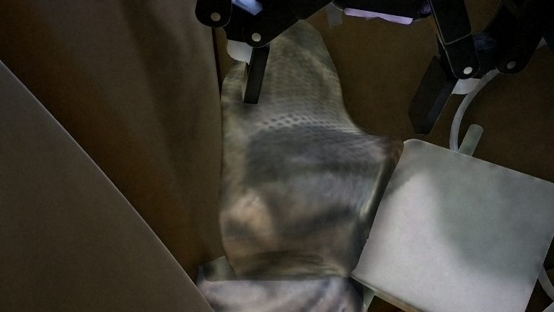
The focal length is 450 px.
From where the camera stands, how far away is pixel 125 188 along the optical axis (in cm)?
14.8

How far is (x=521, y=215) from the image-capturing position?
0.184 m

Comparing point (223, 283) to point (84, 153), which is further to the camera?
point (223, 283)

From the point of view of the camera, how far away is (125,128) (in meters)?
0.140

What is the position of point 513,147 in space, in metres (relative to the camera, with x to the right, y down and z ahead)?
(0.129, -0.005, 0.247)

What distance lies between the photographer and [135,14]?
160mm

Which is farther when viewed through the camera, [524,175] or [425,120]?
[425,120]

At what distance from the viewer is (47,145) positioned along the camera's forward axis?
0.293ft

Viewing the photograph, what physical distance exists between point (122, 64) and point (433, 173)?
13.8 centimetres

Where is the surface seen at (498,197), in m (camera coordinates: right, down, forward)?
(0.093, 0.017, 0.190)

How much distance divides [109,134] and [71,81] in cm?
2.0

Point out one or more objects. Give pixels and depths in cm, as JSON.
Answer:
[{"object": "white charger", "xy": [499, 235], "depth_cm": 18.4}]

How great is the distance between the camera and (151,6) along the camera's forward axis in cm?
17.6

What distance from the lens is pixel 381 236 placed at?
19.9cm

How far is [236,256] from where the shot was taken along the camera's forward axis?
176 mm

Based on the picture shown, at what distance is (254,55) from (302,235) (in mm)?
86

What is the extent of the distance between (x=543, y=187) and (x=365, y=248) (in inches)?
3.02

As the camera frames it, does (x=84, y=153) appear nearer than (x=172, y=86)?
Yes
